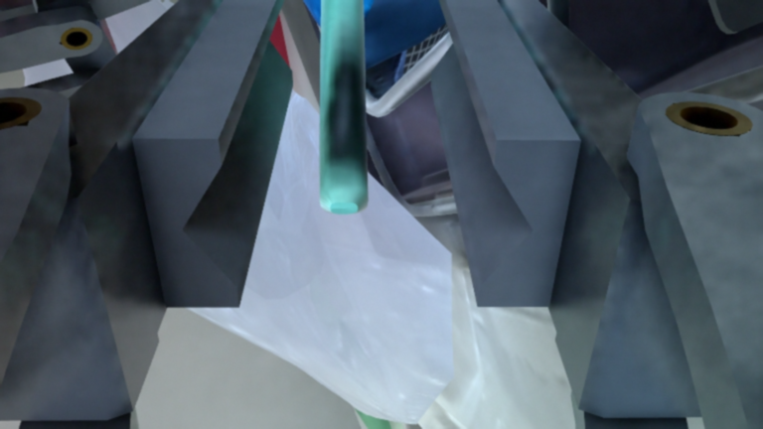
Hey, is the hand aimed at the surface at (97, 20) to within about 2.5 centimetres? nope
How far the fingers are from the surface at (98, 6)? The distance separating the surface at (98, 6) from the fingertips is 5.9 centimetres.
In the approach direction, what's the distance between the fingertips and the surface at (64, 38)? The axial distance from the jaws to the surface at (64, 38) is 1.9 centimetres.
How far past the fingertips, in the pointing direction, is the surface at (97, 20)? Along where the gripper points, the separation between its tips and the surface at (97, 20) is 2.6 centimetres.
Where is the surface at (64, 38) left-right relative to the gripper fingers, and how far? The lateral shift required before the jaws line up with the surface at (64, 38) is 5.9 centimetres left.
